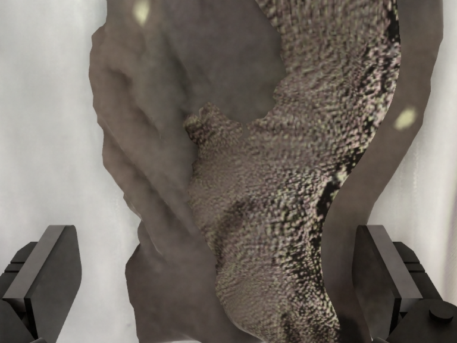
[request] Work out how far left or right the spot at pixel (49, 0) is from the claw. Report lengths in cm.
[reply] Left 5.8 centimetres
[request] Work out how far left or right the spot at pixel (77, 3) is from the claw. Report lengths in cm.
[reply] Left 4.9 centimetres
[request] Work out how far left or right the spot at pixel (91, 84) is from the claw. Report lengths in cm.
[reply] Left 3.8 centimetres
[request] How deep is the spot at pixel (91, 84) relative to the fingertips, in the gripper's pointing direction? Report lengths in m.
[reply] 0.011 metres
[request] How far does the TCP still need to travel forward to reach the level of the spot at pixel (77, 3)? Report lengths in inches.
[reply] 1.9 inches
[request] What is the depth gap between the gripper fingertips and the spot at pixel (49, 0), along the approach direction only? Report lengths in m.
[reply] 0.045 metres
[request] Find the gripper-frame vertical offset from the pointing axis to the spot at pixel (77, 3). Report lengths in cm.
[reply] Up 6.7 centimetres
